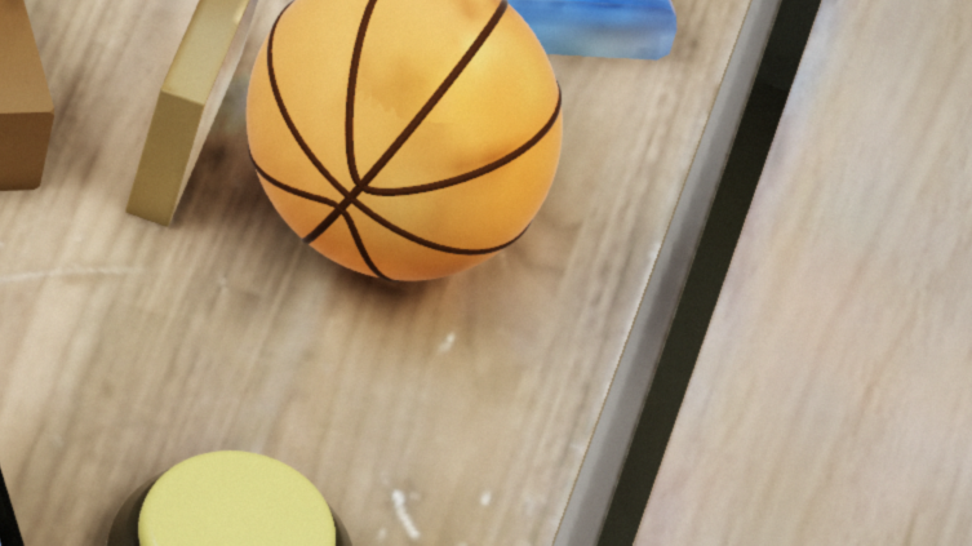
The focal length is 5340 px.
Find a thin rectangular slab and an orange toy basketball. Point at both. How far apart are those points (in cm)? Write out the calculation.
Thin rectangular slab: at (178, 131), depth ≈ 194.9 cm
Orange toy basketball: at (344, 103), depth ≈ 190.6 cm
Gap across the image ≈ 6.3 cm
Depth gap = 194.9 − 190.6 = 4.3 cm
Straight-line distance = √(gap across the image² + depth gap²) = √(6.3² + 4.3²) = 7.6 cm
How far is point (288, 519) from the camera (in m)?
1.858
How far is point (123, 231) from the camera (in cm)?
198.1
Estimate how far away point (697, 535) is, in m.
1.871
